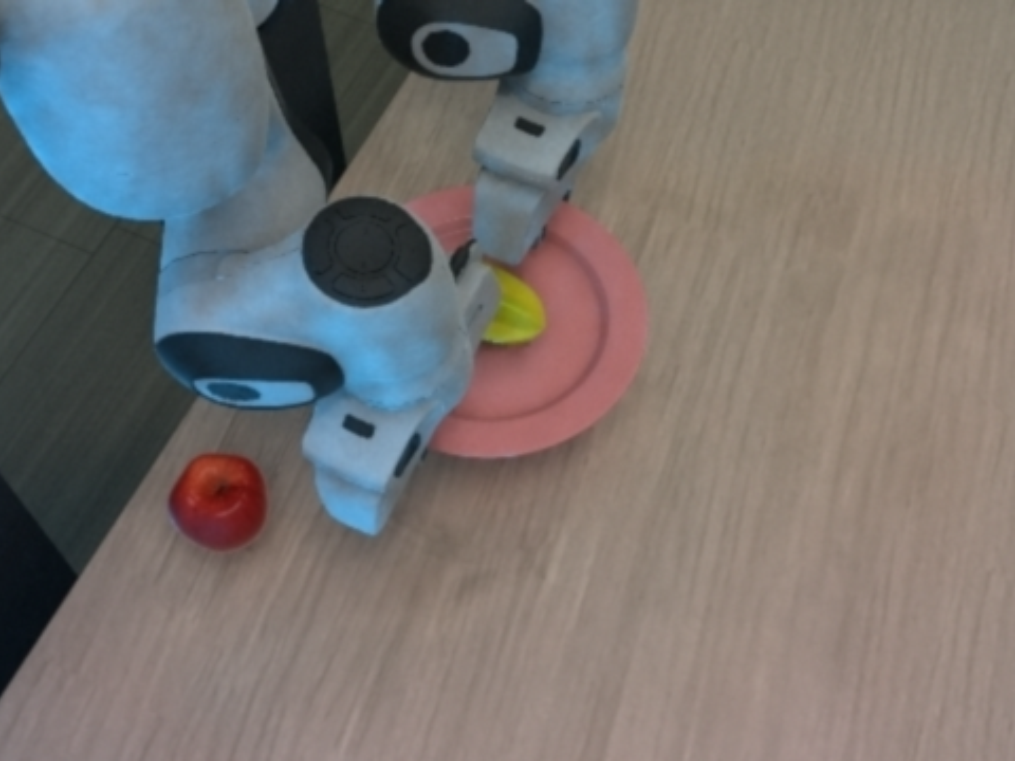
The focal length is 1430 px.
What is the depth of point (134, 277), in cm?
203.0
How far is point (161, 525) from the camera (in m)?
1.128
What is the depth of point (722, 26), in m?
1.392
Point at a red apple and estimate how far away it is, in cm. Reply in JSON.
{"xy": [223, 487], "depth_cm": 106.4}
